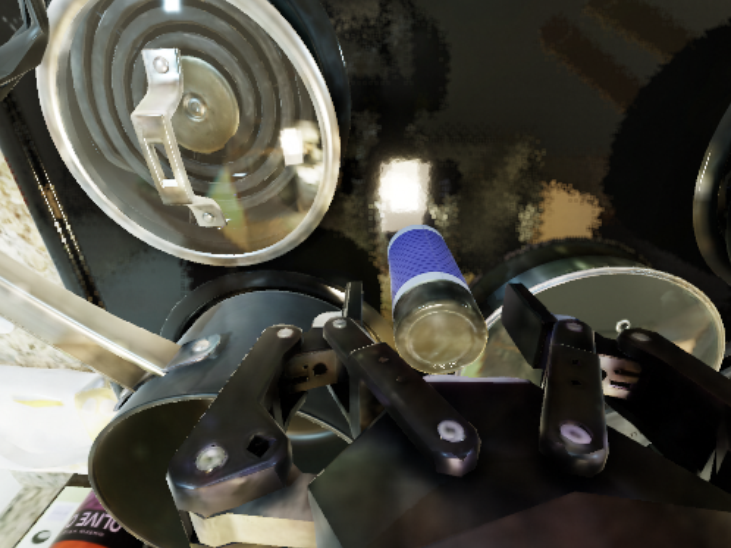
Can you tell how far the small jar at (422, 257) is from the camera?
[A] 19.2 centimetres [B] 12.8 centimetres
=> A
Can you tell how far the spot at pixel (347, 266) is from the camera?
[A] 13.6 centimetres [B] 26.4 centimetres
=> B
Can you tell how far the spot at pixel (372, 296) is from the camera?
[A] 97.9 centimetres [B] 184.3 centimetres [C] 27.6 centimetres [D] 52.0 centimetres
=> C
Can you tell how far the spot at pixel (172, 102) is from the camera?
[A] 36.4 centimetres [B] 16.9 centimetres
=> B
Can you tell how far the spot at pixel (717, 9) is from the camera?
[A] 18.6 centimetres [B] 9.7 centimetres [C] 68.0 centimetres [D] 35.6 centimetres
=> A
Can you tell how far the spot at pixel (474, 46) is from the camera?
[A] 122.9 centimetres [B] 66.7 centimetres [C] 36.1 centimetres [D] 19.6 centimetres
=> D
